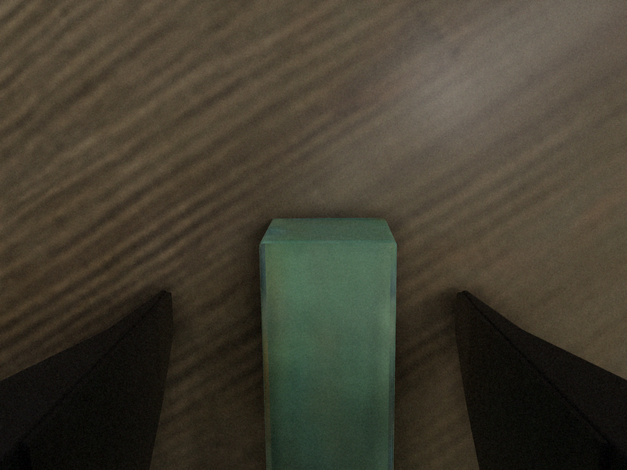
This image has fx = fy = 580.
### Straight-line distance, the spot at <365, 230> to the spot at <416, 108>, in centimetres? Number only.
3.5

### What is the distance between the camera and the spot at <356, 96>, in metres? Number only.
0.145

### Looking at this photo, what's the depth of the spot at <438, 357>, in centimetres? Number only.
15.8

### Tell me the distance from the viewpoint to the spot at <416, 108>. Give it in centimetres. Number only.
14.5

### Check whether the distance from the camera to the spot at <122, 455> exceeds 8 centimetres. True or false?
True.

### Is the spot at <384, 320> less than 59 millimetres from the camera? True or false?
False.

